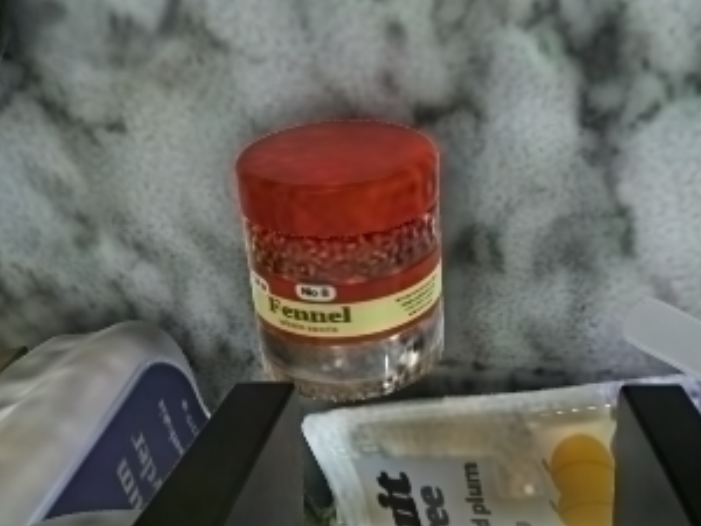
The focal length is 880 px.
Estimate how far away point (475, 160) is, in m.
0.21
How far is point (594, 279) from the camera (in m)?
0.22
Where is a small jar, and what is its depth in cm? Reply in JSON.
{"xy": [346, 309], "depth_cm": 18.2}
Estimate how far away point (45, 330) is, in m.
0.25
